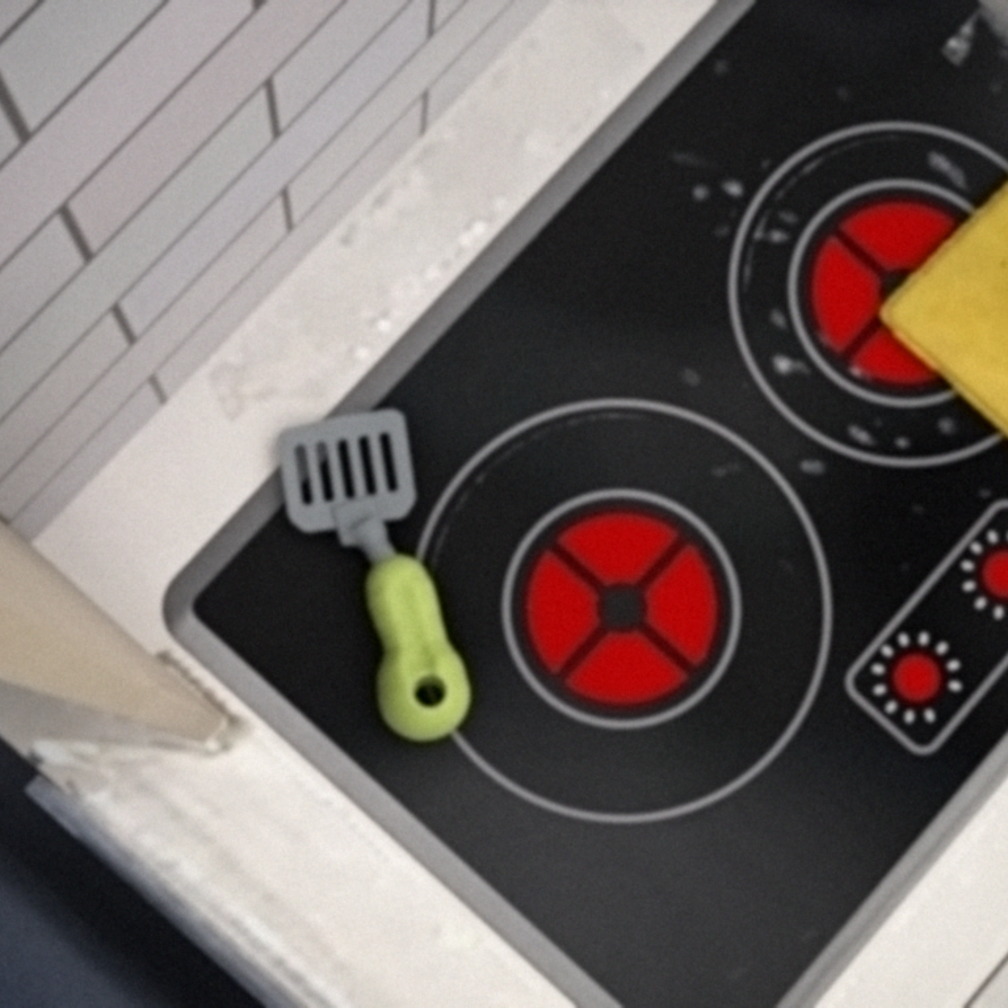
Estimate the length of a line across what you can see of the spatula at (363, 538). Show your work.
Real size ≈ 8.8 cm
Edges: (334, 417), (411, 737)
Size in the image = √((411 - 334)² + (737 - 417)²) = 329 px
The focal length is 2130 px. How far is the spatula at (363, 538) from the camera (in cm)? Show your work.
Distance from the camera = focal length × real size / size in the image = 2130 × 8.8 / 329 = 57.0 cm
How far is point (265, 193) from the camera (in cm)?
48.4
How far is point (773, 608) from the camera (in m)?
0.57
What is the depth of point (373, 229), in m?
0.57
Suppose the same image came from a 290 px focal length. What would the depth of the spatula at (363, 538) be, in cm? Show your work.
Distance from the camera = focal length × real size / size in the image = 290 × 8.8 / 329 = 7.8 cm
